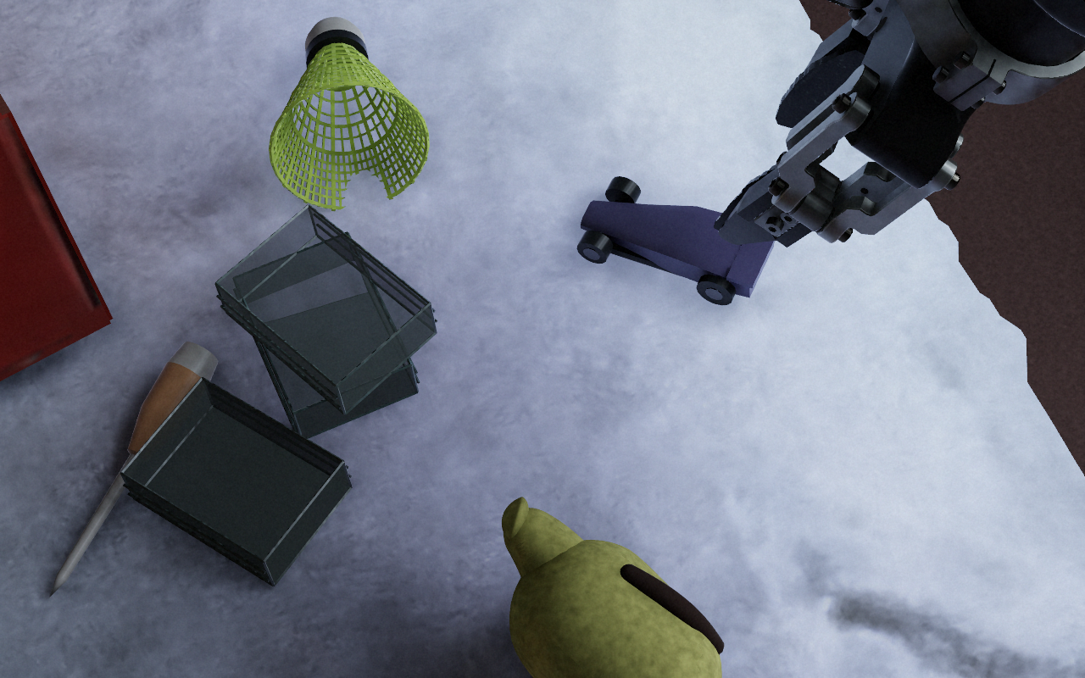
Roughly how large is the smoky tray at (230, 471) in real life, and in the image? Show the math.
Physical size ≈ 6.7 cm
Opposite edges: (157, 428), (319, 530)
Size in pixels = √((319 − 157)² + (530 − 428)²) = 191 px
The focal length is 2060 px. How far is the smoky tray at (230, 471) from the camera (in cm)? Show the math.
Distance = focal length × physical size ÷ size in pixels = 2060 × 6.7 ÷ 191 = 72.3 cm
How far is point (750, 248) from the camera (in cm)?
73.6
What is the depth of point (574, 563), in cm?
63.4
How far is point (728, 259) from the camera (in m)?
0.73
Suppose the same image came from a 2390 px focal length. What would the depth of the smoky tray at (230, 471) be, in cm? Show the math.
Distance = focal length × physical size ÷ size in pixels = 2390 × 6.7 ÷ 191 = 83.8 cm
